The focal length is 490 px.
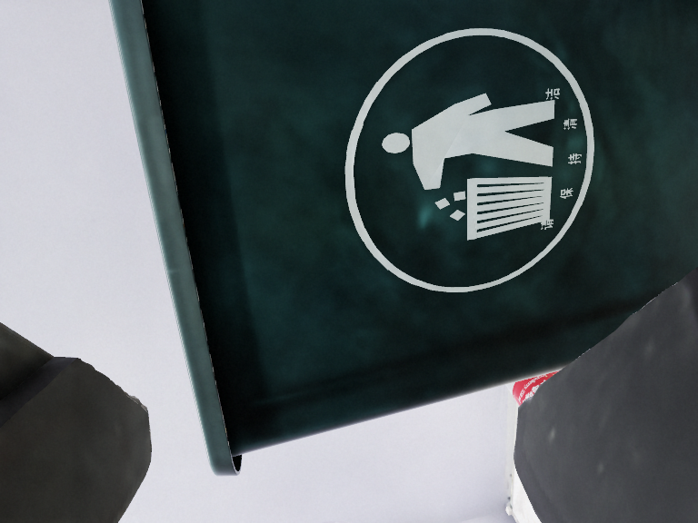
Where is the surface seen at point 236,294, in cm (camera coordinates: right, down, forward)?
(-5.5, 1.6, 23.9)

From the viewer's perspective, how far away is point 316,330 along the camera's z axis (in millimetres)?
255

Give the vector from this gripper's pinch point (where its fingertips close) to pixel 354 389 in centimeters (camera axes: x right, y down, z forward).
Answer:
(0.7, 5.1, 19.4)

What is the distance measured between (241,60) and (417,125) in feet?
0.276

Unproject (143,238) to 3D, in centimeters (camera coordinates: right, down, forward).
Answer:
(-23.5, -2.6, 56.3)

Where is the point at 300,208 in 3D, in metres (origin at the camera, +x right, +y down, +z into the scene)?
(-0.023, -0.025, 0.232)

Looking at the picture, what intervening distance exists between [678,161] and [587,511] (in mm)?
277

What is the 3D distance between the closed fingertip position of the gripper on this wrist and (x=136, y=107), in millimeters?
167

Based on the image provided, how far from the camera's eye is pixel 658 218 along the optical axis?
0.282 m

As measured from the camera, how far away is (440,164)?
0.784ft

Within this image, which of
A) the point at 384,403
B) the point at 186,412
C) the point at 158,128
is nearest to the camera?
the point at 158,128

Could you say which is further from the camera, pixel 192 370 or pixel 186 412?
pixel 186 412

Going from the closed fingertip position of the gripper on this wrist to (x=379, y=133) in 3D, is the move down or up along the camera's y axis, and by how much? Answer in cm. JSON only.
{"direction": "up", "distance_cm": 8.0}

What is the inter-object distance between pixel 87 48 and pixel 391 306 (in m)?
0.431

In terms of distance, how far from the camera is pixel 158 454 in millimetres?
673

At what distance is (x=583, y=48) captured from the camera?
0.792 ft

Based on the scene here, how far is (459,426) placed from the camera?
736mm

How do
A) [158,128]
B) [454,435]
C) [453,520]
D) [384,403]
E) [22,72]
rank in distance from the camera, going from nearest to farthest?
[158,128], [384,403], [22,72], [454,435], [453,520]

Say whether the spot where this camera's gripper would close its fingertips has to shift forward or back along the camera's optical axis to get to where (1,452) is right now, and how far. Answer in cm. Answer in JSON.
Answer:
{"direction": "back", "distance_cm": 3.2}

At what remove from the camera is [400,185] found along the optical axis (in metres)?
0.238

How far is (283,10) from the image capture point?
0.684 ft

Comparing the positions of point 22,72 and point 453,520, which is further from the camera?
point 453,520

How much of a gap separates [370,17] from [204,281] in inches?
5.57

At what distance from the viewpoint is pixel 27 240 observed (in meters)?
0.544

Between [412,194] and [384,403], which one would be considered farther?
[384,403]

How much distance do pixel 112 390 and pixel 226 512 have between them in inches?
29.97
